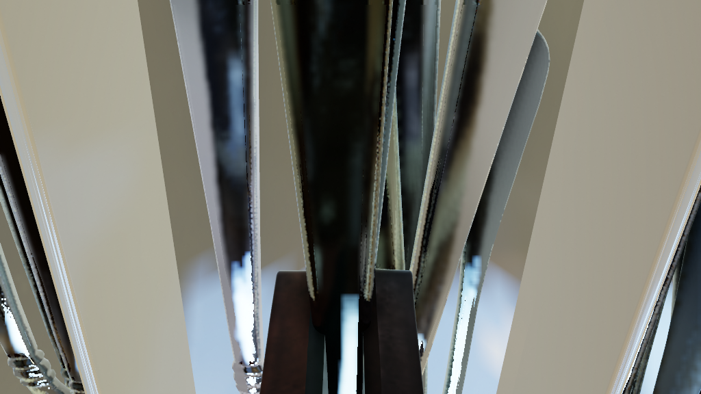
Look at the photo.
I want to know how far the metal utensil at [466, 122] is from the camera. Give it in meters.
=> 0.119 m
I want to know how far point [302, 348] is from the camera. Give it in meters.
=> 0.096 m
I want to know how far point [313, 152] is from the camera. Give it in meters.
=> 0.084 m
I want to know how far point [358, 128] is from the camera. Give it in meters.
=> 0.082 m
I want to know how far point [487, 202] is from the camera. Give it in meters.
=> 0.135 m
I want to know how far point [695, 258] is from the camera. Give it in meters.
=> 0.126 m
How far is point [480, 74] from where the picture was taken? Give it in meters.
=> 0.115 m
